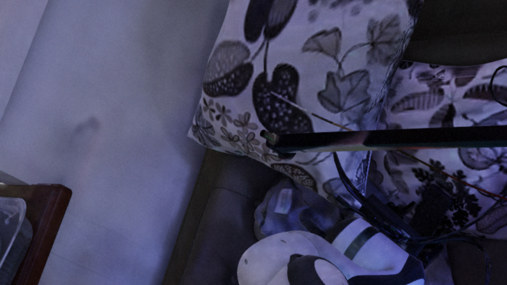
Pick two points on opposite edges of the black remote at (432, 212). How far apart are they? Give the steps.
Physical size ≈ 5.3 cm
Opposite edges: (419, 205), (443, 218)
Size in pixels = √((443 - 419)² + (218 - 205)²) = 27 px
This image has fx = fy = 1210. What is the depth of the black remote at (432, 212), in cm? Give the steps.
Depth = focal length · physical size / size in pixels = 1210 · 5.3 / 27 = 237.5 cm
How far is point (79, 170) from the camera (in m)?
2.40
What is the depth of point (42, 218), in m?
2.24
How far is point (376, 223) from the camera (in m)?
2.16
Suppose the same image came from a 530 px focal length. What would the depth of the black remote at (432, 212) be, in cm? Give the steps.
Depth = focal length · physical size / size in pixels = 530 · 5.3 / 27 = 104.0 cm
